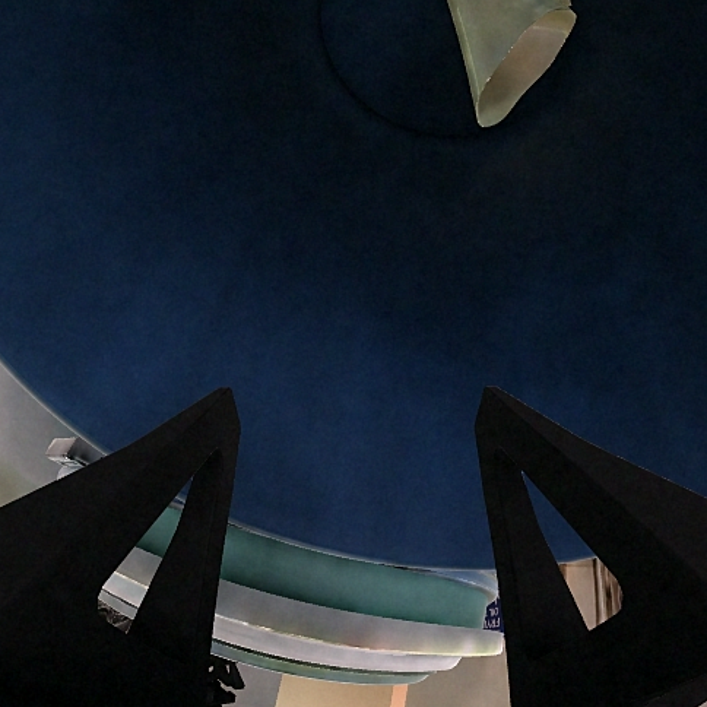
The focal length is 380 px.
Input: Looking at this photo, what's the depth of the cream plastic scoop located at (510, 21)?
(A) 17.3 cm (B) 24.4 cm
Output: (B)
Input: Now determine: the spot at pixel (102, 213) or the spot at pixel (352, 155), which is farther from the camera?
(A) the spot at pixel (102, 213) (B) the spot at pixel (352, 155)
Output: (B)
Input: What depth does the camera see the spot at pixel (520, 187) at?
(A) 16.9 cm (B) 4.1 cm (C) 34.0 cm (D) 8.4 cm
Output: (C)
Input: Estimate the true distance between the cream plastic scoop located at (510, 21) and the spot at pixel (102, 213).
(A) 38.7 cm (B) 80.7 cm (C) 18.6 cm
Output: (A)
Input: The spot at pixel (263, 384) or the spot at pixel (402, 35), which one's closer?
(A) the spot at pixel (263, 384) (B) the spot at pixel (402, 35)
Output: (A)
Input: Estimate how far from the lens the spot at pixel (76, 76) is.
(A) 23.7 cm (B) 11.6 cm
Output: (B)
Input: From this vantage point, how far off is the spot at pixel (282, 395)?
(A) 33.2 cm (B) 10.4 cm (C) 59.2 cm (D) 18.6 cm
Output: (D)
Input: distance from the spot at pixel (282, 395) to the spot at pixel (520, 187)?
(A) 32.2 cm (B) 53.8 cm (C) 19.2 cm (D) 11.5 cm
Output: (A)
